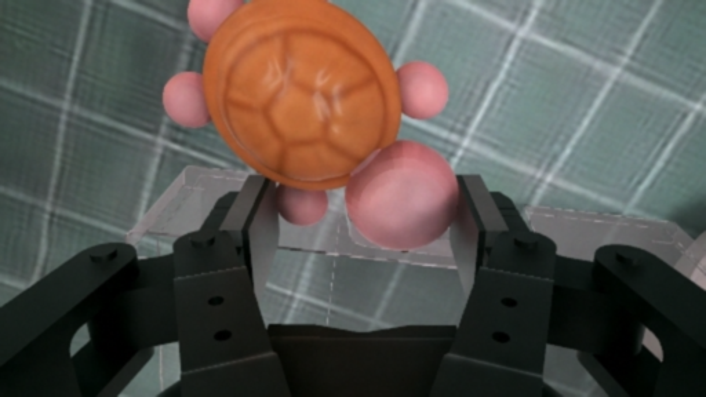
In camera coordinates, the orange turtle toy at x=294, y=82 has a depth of 4.9 in.
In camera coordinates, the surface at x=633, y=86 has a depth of 8.5 in.
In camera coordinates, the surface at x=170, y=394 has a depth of 3.0 in.
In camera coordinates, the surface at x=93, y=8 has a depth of 8.2 in.
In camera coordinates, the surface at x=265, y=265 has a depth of 5.5 in.
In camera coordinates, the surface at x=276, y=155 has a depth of 5.3 in.
